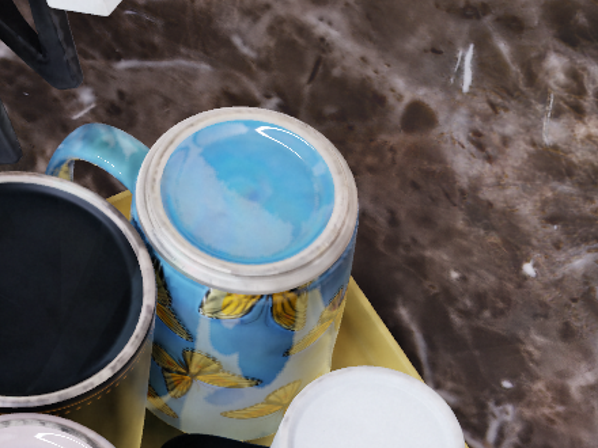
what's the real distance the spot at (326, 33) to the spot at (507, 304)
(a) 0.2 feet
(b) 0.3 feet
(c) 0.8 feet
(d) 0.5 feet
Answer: d
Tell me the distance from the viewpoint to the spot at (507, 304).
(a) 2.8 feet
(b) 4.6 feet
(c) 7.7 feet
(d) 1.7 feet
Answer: b
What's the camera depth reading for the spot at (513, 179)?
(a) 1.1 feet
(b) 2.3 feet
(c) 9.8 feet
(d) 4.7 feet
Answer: d
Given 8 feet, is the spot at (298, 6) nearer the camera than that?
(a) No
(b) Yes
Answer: b
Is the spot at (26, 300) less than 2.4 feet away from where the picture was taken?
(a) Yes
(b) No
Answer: b
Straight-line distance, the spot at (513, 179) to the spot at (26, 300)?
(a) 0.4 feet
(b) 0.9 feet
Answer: b
